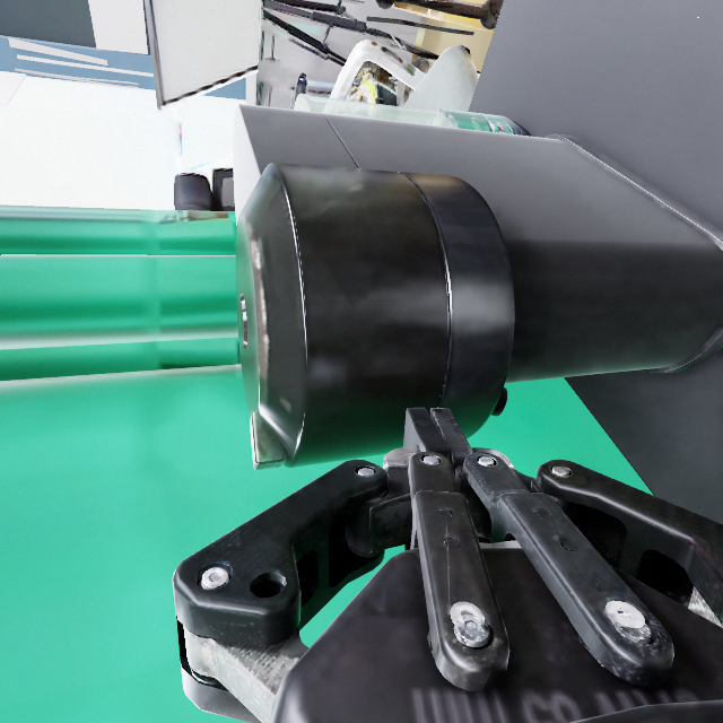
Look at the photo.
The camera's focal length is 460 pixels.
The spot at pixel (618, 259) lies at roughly 25.6 centimetres from the camera.
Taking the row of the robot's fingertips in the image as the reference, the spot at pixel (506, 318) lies above it.
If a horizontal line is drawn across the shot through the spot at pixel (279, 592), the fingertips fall above it.
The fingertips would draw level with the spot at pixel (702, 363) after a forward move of 13.9 centimetres.
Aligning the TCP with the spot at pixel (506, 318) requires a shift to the right.
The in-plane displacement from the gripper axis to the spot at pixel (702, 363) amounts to 22.0 centimetres to the right and 1.9 centimetres down.
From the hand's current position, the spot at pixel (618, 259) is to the right.
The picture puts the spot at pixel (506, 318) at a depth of 19.4 centimetres.
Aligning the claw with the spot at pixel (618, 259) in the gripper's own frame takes 12.4 centimetres to the right and 5.6 centimetres up.
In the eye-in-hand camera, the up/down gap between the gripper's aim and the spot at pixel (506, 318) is 3.7 centimetres up.
